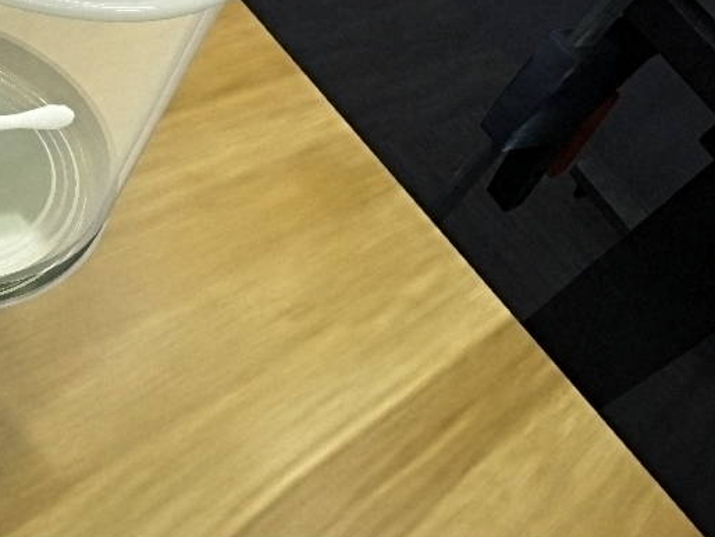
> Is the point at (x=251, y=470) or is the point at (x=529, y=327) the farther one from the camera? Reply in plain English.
Of the point at (x=251, y=470) and the point at (x=529, y=327), the more distant from the viewpoint is the point at (x=529, y=327).
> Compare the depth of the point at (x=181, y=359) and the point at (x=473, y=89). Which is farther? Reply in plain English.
In this photo, of the point at (x=181, y=359) and the point at (x=473, y=89), the more distant one is the point at (x=473, y=89).
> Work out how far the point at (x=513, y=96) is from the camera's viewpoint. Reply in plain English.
The z-distance from the camera to the point at (x=513, y=96) is 43.1 cm.
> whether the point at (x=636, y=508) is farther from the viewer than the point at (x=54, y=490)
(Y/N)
Y
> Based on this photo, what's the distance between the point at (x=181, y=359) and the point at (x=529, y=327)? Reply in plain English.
The estimated distance from the point at (x=529, y=327) to the point at (x=181, y=359) is 41.2 cm.
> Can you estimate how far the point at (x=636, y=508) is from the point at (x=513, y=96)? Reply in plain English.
The point at (x=513, y=96) and the point at (x=636, y=508) sit about 21.9 cm from each other.
